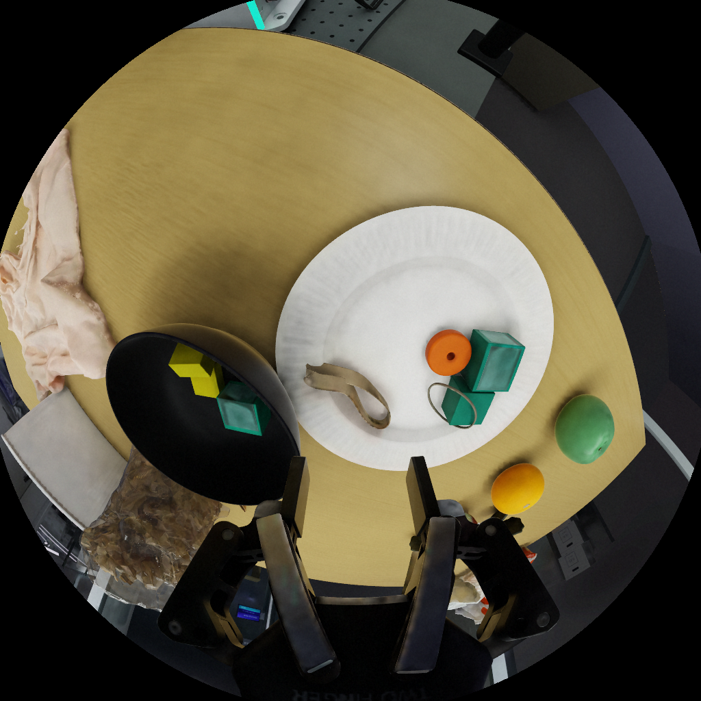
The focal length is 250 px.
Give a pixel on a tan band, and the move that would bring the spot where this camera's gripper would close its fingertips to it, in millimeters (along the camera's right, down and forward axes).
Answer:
[321,374], offset (-25, -44, 50)

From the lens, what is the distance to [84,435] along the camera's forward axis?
0.220 m

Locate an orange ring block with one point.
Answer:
[441,355]

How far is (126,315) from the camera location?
0.173m

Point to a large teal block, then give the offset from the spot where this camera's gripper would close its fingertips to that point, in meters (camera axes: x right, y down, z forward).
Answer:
[499, 371], offset (0.106, -0.046, 0.037)

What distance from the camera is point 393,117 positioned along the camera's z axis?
4.43 inches

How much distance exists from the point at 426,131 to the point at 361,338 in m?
0.158

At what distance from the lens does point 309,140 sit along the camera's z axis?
12.1 centimetres

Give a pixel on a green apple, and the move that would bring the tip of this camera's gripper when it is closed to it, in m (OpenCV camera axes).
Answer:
[591, 429], offset (0.247, 0.021, 0.040)

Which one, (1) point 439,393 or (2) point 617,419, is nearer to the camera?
(1) point 439,393

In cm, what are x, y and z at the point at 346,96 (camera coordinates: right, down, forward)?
(-0.3, -16.9, 10.5)

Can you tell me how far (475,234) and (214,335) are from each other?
0.567 feet

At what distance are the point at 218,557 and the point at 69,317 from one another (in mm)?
282

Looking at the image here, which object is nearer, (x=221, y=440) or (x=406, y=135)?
(x=406, y=135)

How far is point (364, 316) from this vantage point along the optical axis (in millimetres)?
175

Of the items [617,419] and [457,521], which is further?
[617,419]

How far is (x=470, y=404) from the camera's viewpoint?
0.559 feet

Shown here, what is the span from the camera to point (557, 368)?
0.197 meters

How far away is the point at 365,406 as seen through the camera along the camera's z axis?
0.211m

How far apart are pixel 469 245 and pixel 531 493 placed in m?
0.290

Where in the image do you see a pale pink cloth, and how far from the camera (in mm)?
(85,335), 152 mm

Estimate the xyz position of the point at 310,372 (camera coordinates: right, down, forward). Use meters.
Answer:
(-0.028, 0.015, 0.173)
